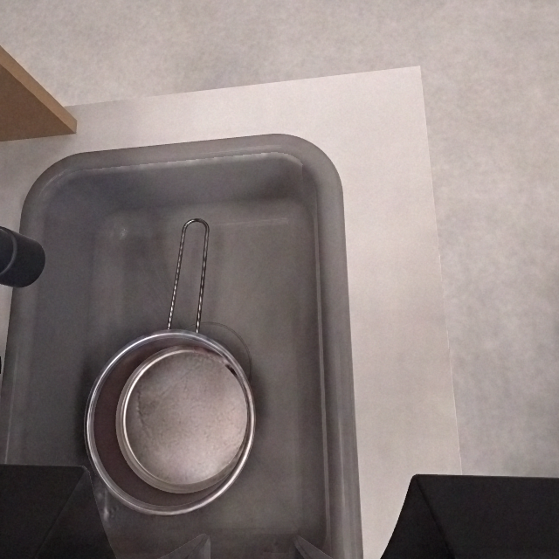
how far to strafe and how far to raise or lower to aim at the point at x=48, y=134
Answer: 4.9 inches to the left; 4.3 inches up
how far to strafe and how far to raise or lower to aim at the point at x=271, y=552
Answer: 0.2 inches to the right; 4.2 inches down
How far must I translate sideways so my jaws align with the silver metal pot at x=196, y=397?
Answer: 1.6 inches to the left
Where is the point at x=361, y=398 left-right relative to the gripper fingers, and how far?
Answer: 1.9 inches to the right
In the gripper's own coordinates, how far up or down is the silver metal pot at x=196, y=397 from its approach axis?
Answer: 1.8 inches down
